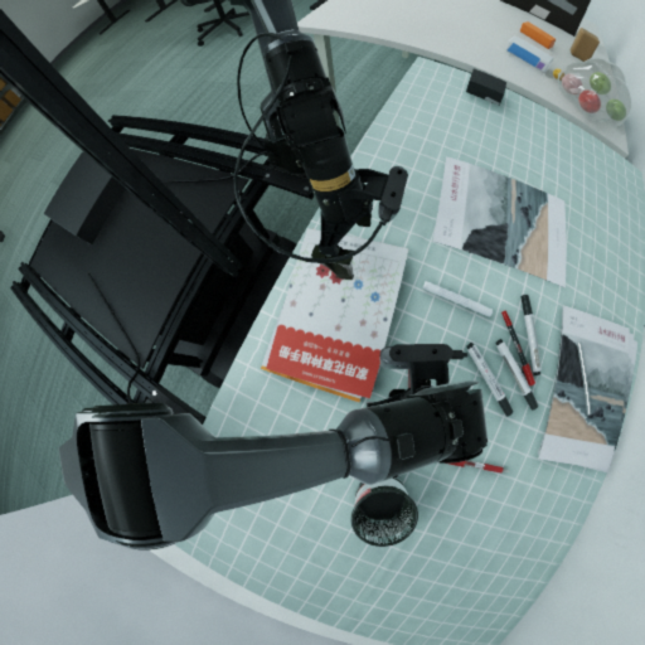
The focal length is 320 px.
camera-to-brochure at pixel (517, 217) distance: 51.5 cm
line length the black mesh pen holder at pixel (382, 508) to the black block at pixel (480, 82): 93.3 cm
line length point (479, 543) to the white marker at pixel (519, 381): 30.3 cm
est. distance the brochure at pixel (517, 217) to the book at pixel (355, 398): 46.3 cm
